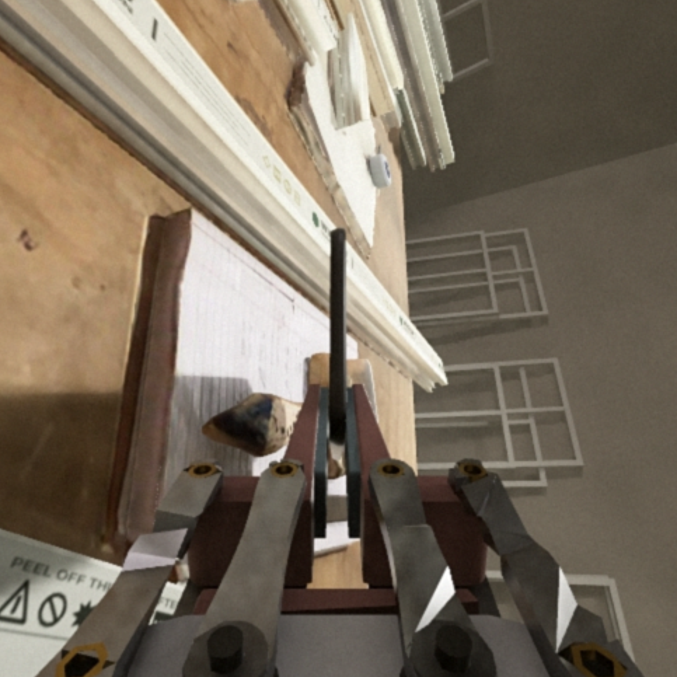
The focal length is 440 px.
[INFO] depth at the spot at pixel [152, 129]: 28cm
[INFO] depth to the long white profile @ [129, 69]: 24cm
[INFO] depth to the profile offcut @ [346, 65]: 71cm
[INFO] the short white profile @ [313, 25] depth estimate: 56cm
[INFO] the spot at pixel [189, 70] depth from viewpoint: 27cm
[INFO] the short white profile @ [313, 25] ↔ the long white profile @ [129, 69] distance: 41cm
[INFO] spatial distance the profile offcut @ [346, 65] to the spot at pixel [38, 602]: 78cm
